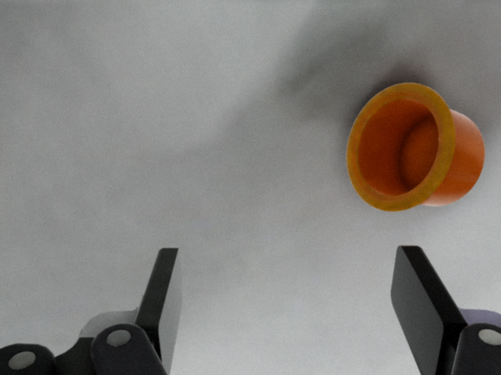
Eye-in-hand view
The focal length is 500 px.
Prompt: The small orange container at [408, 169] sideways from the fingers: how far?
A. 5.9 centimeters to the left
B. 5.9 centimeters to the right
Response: B.

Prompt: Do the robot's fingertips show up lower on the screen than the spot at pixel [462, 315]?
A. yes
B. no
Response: B.

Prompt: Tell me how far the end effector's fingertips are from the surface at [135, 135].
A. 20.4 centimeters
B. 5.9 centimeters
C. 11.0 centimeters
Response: C.

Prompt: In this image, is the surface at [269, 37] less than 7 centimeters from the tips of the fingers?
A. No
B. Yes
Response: A.

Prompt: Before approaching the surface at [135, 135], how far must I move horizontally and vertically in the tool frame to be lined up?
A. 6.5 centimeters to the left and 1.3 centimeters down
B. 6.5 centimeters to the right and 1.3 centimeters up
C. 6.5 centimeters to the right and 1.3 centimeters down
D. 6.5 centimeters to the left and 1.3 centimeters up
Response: D.

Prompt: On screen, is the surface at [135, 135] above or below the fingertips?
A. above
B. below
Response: A.

